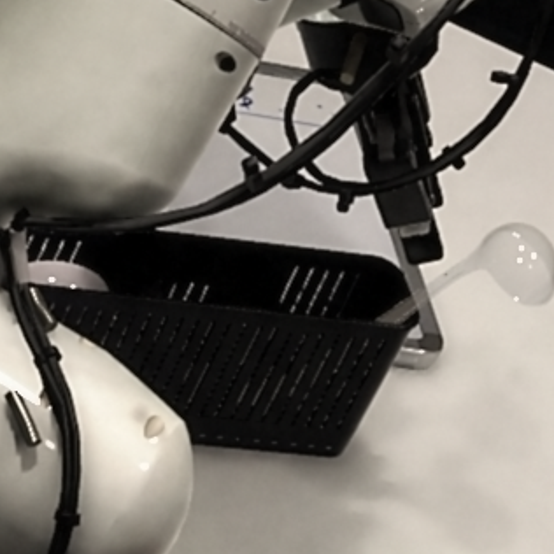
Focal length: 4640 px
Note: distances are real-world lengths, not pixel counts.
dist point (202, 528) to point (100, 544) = 75 cm
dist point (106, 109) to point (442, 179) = 113 cm
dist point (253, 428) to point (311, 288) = 9 cm
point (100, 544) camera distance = 192 cm
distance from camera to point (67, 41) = 193 cm
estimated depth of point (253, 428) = 273 cm
